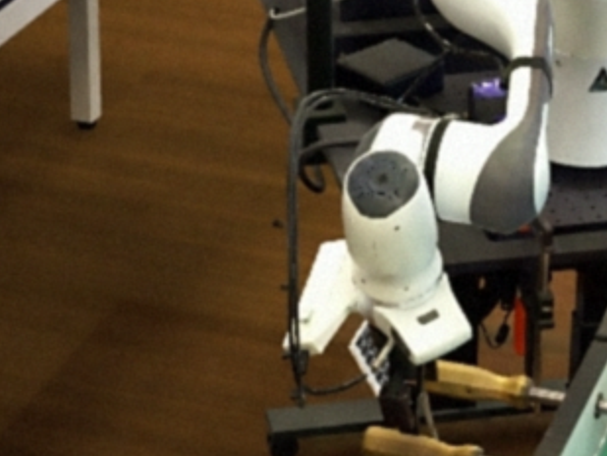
Prompt: Is the spot at pixel [342, 260] set back farther from the camera than the spot at pixel [588, 203]? Reply YES or NO.
Response: NO.

Prompt: Is the spot at pixel [464, 266] set back farther from the camera than the spot at pixel [507, 2]? Reply YES or NO.
Response: YES.

Prompt: Is the spot at pixel [144, 297] set back farther from the camera than the spot at pixel [431, 311]? Reply YES or NO.
Response: YES.

Prompt: Based on this photo, what's the distance between the spot at pixel [588, 203] and the spot at pixel [431, 311]?
Response: About 0.70 m.

Prompt: How long would a straight line from the spot at pixel [144, 297] to the spot at pixel [527, 122] be?
Response: About 2.21 m.

